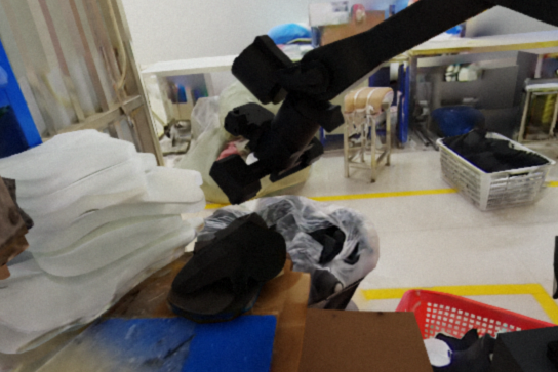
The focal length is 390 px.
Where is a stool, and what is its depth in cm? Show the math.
Location: (358, 99)
Endpoints: (366, 167), (368, 87)
Size in the image = sqrt((368 - 366)^2 + (167 - 87)^2) = 80 px
Real size: about 50.8 cm
Depth = focal length * real size / size in the image = 390 * 50.8 / 80 = 247.7 cm
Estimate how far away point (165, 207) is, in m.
0.602
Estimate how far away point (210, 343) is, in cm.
51.4
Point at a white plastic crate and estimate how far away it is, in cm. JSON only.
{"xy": [474, 163], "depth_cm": 213.3}
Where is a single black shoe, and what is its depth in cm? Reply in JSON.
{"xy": [255, 251], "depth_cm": 61.9}
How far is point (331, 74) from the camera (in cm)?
40.9
